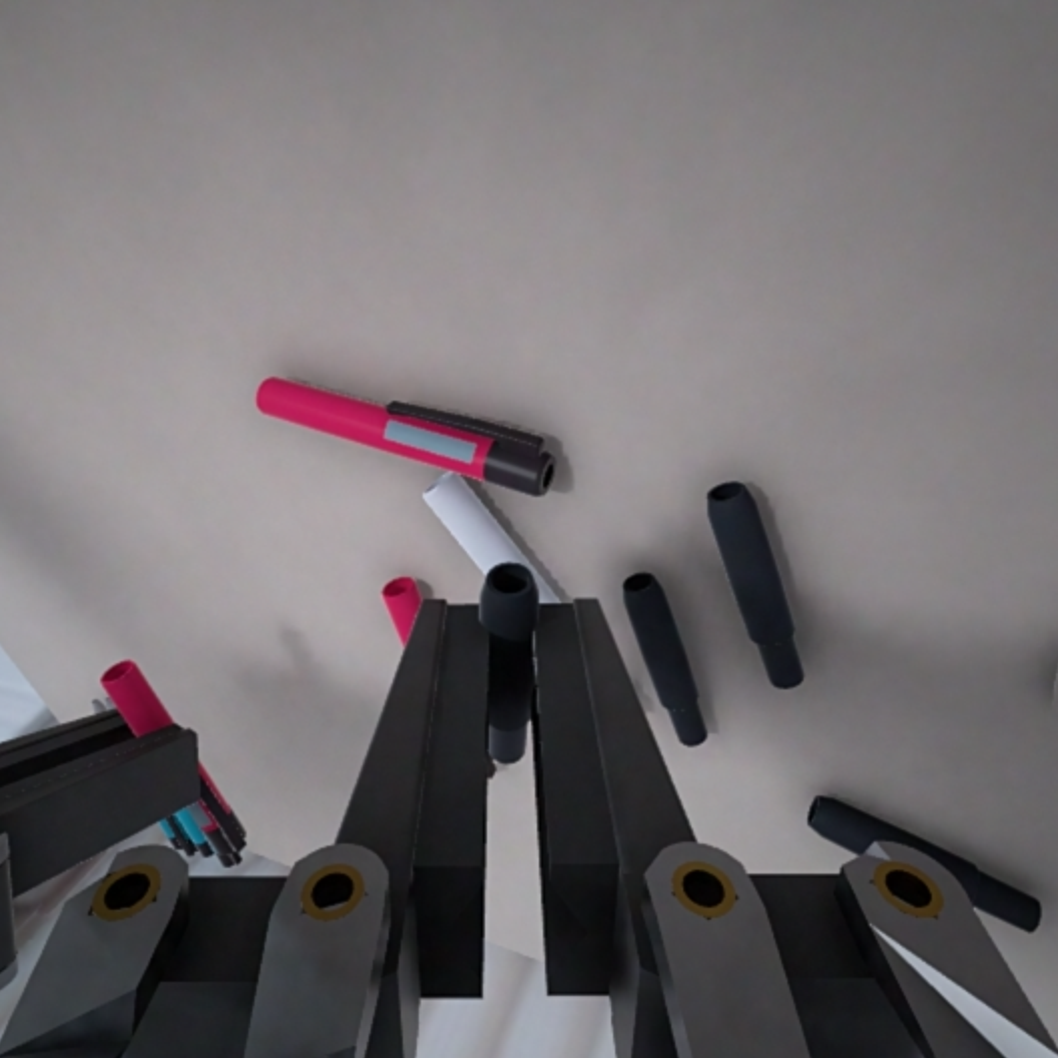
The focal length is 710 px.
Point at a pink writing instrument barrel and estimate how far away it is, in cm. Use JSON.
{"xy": [501, 457], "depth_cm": 16.2}
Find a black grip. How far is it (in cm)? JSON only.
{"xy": [648, 596], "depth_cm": 16.5}
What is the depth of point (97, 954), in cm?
6.3
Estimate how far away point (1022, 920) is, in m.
0.164
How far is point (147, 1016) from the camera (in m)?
0.067
